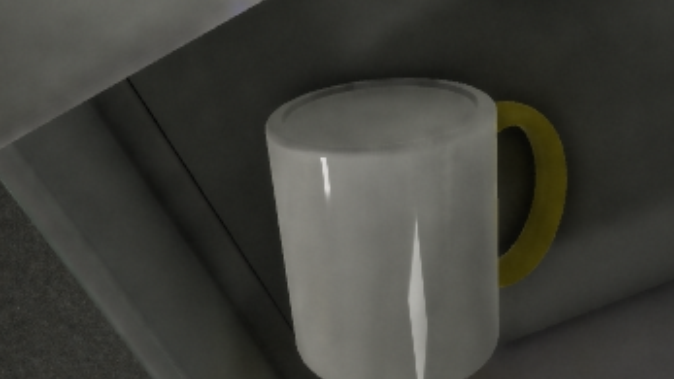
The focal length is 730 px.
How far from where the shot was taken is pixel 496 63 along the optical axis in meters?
0.294

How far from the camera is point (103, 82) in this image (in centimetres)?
9.8

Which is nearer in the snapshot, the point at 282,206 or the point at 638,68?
the point at 282,206

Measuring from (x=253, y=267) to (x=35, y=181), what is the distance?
0.117m

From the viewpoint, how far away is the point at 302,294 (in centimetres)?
26.5

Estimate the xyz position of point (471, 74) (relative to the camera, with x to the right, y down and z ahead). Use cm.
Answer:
(5.4, -4.6, 29.6)

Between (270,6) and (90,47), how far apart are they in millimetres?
200

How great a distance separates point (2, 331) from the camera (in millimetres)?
1220

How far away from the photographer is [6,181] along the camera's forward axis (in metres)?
0.248

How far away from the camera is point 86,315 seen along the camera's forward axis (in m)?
1.201

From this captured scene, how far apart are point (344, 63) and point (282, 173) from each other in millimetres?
70

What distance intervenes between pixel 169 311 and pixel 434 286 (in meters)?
0.112

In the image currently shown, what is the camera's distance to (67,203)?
0.847 ft

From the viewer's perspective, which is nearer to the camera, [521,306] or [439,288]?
[439,288]

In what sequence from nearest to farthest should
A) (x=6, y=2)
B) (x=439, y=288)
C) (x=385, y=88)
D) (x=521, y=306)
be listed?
1. (x=6, y=2)
2. (x=439, y=288)
3. (x=385, y=88)
4. (x=521, y=306)

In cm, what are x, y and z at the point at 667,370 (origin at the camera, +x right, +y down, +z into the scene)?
(13.0, 7.1, 29.1)

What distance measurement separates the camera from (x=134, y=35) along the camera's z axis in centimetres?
9.3

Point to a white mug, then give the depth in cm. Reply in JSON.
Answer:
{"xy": [383, 294], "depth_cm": 24.5}
